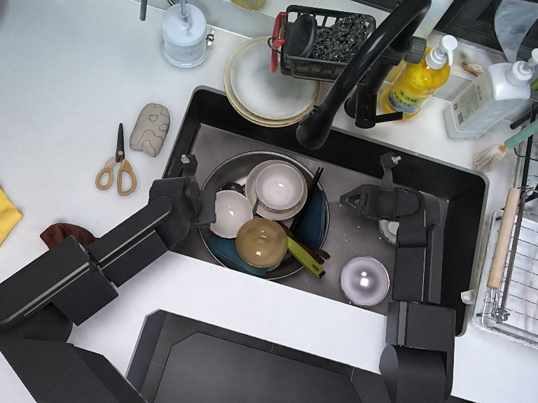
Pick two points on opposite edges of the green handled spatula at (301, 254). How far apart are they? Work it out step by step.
True size ≈ 11.4 cm
Endpoints: (288, 241), (322, 276)
Apparent size = √((322 - 288)² + (276 - 241)²) = 49 px
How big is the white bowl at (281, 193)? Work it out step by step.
True size ≈ 11.3 cm
Endpoints: (255, 186), (303, 186)
Apparent size = 303 - 255 = 48 px
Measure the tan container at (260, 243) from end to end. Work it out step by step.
True size ≈ 11.9 cm
Endpoints: (235, 242), (287, 242)
Apparent size = 287 - 235 = 52 px
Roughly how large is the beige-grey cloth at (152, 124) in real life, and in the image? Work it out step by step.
True size ≈ 10.6 cm
Endpoints: (142, 150), (161, 104)
Apparent size = √((161 - 142)² + (150 - 104)²) = 50 px
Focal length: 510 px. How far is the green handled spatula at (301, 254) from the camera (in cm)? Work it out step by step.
Distance from the camera = focal length · true size / apparent size = 510 · 11.4 / 49 = 118.7 cm
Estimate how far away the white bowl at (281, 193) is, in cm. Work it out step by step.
Distance from the camera = focal length · true size / apparent size = 510 · 11.3 / 48 = 120.1 cm
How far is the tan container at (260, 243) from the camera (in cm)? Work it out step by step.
Distance from the camera = focal length · true size / apparent size = 510 · 11.9 / 52 = 116.7 cm
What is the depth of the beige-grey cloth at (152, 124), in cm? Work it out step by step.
Distance from the camera = focal length · true size / apparent size = 510 · 10.6 / 50 = 108.1 cm
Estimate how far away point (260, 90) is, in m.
1.097
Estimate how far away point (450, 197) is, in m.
1.305
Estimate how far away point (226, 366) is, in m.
1.534
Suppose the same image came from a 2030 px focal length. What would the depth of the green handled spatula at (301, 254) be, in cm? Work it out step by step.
Distance from the camera = focal length · true size / apparent size = 2030 · 11.4 / 49 = 472.3 cm
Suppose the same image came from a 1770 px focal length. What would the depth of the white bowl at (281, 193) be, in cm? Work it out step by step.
Distance from the camera = focal length · true size / apparent size = 1770 · 11.3 / 48 = 416.7 cm
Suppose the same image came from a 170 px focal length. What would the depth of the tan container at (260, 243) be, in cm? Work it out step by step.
Distance from the camera = focal length · true size / apparent size = 170 · 11.9 / 52 = 38.9 cm
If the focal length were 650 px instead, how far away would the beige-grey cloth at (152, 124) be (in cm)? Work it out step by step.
Distance from the camera = focal length · true size / apparent size = 650 · 10.6 / 50 = 137.8 cm
